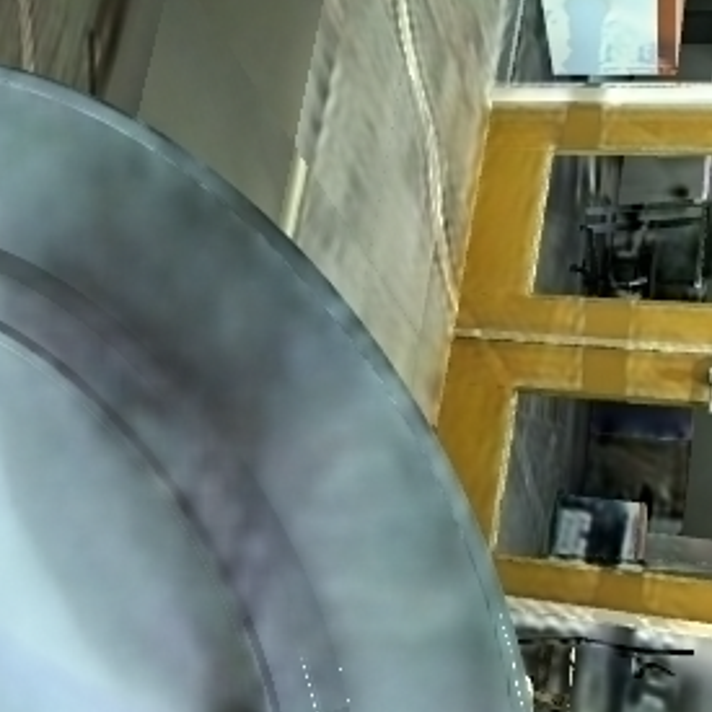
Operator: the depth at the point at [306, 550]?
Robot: The distance from the camera to the point at [306, 550] is 143 millimetres.
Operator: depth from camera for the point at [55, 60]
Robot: The point at [55, 60] is at a depth of 1566 millimetres.
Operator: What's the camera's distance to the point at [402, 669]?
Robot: The range from the camera to the point at [402, 669] is 142 millimetres.
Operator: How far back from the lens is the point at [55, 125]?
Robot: The depth of the point at [55, 125] is 151 millimetres.
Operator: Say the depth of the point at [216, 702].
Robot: Looking through the camera, the point at [216, 702] is about 152 millimetres away.
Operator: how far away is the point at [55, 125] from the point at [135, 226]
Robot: The point at [135, 226] and the point at [55, 125] sit about 19 millimetres from each other.
